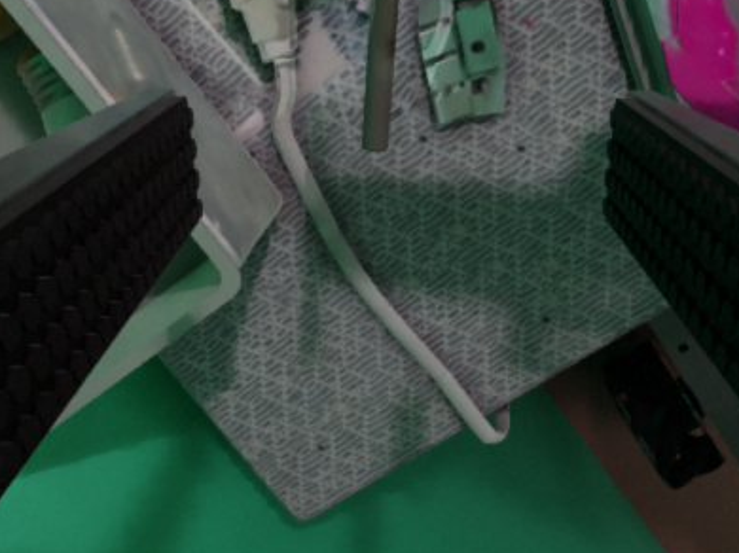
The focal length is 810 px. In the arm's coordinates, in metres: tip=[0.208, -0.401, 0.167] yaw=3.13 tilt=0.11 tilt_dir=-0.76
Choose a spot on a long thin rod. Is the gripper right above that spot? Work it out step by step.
Long thin rod: pixel (379, 142)
Spot straight below the gripper: (437, 75)
Offset right in the image ≈ -0.007 m
Offset up in the image ≈ -0.003 m
Image right, in the arm's axes = (cos(yaw), sin(yaw)) = (cos(3.13), sin(3.13)) = (-1.000, 0.012)
Image up, in the arm's axes = (-sin(yaw), cos(yaw)) = (-0.012, -1.000)
Move = offset right × image right + offset up × image up = -0.007 × (-1.000, 0.012) + (-0.003) × (-0.012, -1.000) = (0.007, 0.003) m
New position = tip + move = (0.208, -0.401) + (0.007, 0.003) = (0.215, -0.398) m
Distance to move = √(0.007² + 0.003²) = 0.008 m
Lined up (within 0.02 m)? 0.008 < 0.02, so yes
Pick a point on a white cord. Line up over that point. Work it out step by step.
White cord: pixel (342, 256)
Spot straight below the gripper: (437, 75)
Offset right in the image ≈ -0.036 m
Offset up in the image ≈ -0.067 m
Image right, in the arm's axes = (cos(yaw), sin(yaw)) = (cos(3.13), sin(3.13)) = (-1.000, 0.012)
Image up, in the arm's axes = (-sin(yaw), cos(yaw)) = (-0.012, -1.000)
Move = offset right × image right + offset up × image up = -0.036 × (-1.000, 0.012) + (-0.067) × (-0.012, -1.000) = (0.037, 0.067) m
New position = tip + move = (0.208, -0.401) + (0.037, 0.067) = (0.245, -0.334) m
Distance to move = √(0.037² + 0.067²) = 0.077 m
Lined up to begin with (within 0.02 m)? 0.077 ≥ 0.02, so no
